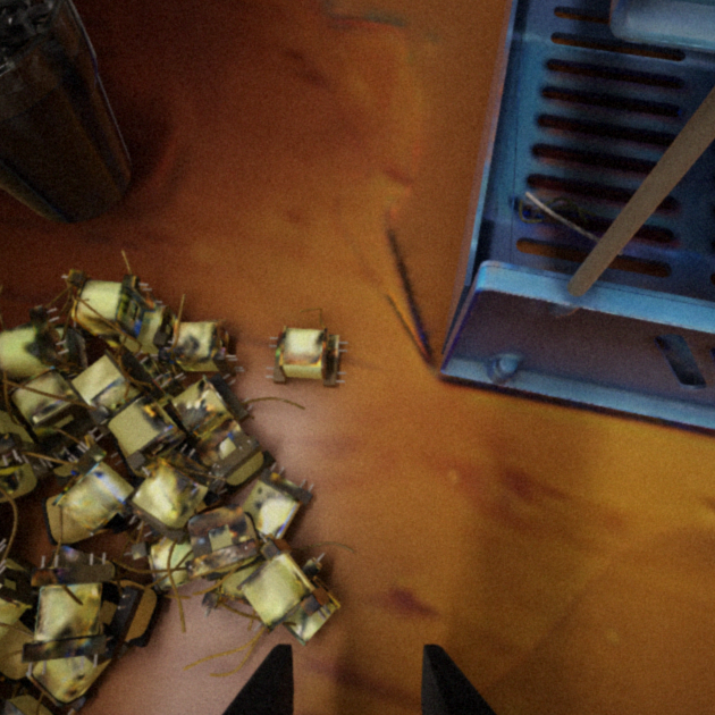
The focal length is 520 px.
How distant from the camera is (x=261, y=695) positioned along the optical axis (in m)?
0.07

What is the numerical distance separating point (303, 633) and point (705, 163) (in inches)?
8.11

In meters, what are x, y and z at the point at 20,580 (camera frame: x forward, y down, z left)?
(0.128, 0.058, 0.087)

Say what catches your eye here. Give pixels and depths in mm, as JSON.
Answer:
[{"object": "heaped yellow coil", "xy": [72, 636], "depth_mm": 115}]

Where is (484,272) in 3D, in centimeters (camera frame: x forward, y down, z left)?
(11.5, -1.8, -2.7)

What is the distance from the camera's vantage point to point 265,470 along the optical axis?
15.3cm

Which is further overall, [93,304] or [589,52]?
[589,52]

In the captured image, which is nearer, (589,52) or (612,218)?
(612,218)

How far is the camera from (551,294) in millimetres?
112

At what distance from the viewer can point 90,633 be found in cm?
11.7

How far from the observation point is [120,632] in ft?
0.41

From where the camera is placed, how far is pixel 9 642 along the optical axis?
128mm

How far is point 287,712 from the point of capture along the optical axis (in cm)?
8.7

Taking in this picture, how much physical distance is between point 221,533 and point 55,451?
56 mm

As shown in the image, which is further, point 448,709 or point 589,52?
point 589,52

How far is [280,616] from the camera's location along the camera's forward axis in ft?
0.39

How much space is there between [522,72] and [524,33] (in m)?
0.02

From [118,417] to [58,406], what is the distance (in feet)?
0.06
